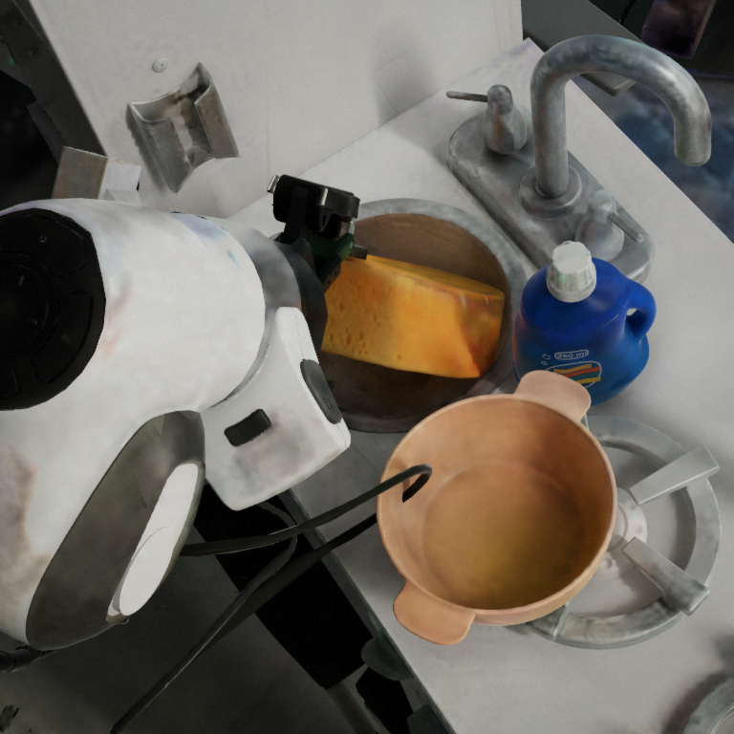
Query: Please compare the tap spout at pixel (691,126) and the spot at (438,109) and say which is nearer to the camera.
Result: tap spout at pixel (691,126)
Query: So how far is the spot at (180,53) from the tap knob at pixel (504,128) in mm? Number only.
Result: 204
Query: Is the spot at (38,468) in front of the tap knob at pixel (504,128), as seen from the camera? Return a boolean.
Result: True
